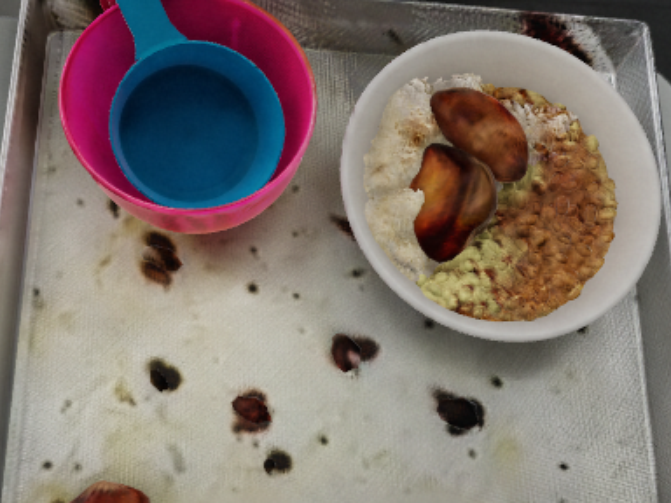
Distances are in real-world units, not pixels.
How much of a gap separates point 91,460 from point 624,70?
0.387 m

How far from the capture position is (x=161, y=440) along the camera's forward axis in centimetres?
42.2

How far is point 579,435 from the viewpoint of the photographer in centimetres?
44.6

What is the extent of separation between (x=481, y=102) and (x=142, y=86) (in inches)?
7.25

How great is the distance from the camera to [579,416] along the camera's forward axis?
44.9 centimetres

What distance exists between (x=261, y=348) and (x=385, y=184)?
0.364 feet

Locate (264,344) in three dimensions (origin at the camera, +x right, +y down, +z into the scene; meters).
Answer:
(-0.038, 0.051, 0.442)

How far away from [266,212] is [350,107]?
3.31 inches

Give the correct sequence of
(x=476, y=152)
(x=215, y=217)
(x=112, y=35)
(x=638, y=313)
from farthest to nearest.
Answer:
1. (x=638, y=313)
2. (x=476, y=152)
3. (x=112, y=35)
4. (x=215, y=217)

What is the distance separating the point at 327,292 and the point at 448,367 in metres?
0.079

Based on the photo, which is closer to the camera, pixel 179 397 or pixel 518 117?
pixel 179 397

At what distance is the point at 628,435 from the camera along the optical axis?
0.449m

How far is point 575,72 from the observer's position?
45.6 cm

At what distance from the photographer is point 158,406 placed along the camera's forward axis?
0.427m

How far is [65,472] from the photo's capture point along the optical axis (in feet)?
1.354

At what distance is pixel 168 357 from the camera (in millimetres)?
434

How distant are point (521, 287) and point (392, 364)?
0.270 ft

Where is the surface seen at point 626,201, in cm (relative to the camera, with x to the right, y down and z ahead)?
(16.4, -2.8, 44.9)

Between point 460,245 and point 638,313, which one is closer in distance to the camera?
point 460,245

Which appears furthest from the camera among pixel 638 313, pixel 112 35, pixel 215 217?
pixel 638 313

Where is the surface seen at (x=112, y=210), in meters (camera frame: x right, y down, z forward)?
(-0.123, -0.023, 0.454)

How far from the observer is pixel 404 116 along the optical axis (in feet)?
1.470

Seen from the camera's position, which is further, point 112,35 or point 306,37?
point 306,37
